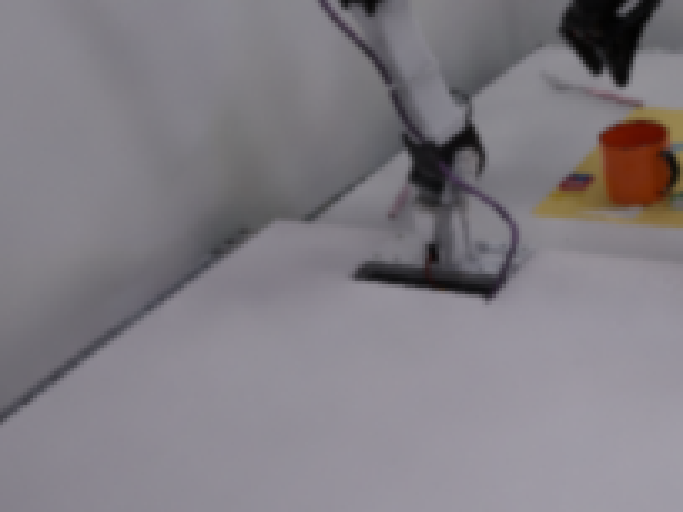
[request] Check the photo: how much farther is the point at (500, 122) than the orange mug seen at (634, 162) in meters? Number only.
[reply] 0.39
[request] quick q: the point at (557, 376) under 0.7 m from the cam?
[reply] No.
[request] I want the one farther from the camera, the point at (41, 389) or the point at (614, 393).
[reply] point at (41, 389)
[request] How long would a straight line from the orange mug seen at (634, 162) to the point at (614, 393) be in meters? Number only.
[reply] 0.44
[request] How far does the camera sit from the point at (236, 356) in meters? Number only.
[reply] 1.68
[request] Could you estimate how far the point at (339, 440) is from the camera in meters? Number only.
[reply] 1.48
